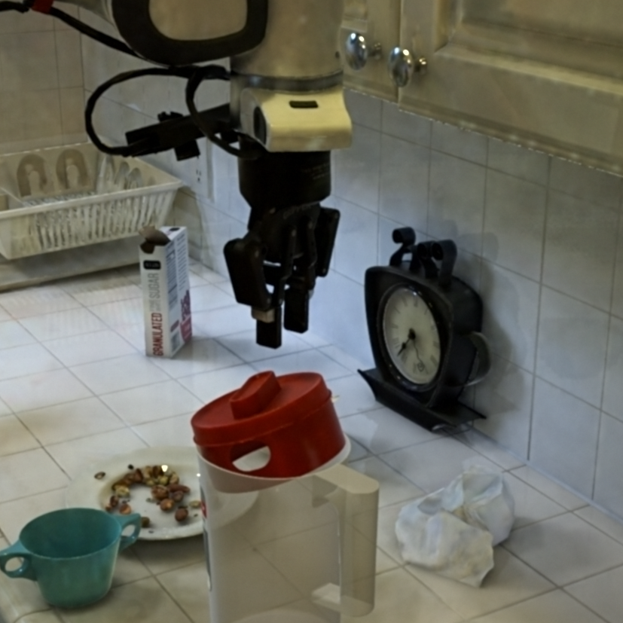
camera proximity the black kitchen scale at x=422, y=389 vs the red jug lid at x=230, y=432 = The red jug lid.
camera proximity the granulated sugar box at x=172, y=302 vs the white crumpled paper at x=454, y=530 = The white crumpled paper.
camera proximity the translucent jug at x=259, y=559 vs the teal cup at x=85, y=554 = The translucent jug.
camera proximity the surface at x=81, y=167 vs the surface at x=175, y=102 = The surface at x=175, y=102.
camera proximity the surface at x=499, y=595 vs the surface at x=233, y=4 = The surface at x=233, y=4.
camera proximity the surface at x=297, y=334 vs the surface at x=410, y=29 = The surface at x=410, y=29.
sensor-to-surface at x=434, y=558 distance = 4.1 feet.
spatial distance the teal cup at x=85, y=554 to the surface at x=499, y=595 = 1.4 feet.
